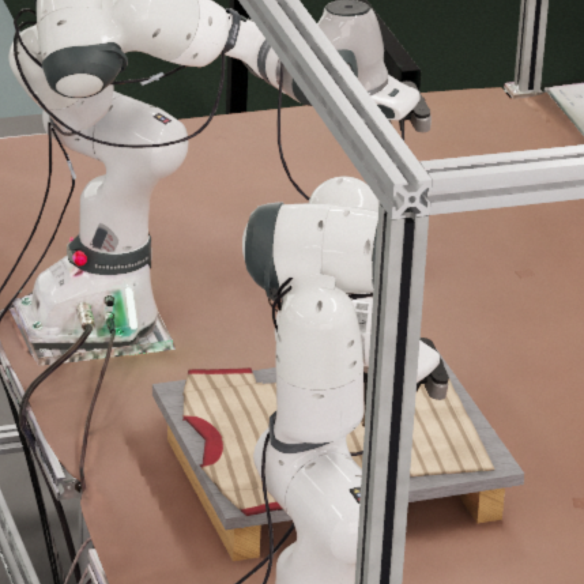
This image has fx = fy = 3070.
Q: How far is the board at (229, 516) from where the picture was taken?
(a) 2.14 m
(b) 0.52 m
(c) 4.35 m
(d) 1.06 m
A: c
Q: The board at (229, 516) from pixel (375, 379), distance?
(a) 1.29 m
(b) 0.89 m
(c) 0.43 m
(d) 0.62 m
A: a
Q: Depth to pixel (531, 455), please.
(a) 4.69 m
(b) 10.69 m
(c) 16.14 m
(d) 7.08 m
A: a
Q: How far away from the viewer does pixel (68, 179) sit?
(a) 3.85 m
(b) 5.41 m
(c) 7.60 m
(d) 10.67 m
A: b
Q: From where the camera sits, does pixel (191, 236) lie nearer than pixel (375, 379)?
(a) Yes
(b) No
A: b
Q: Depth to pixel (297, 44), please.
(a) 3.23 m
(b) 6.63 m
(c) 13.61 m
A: a
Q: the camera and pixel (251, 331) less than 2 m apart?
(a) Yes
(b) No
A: b
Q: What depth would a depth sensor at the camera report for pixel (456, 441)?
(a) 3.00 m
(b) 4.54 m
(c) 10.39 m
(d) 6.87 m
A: b
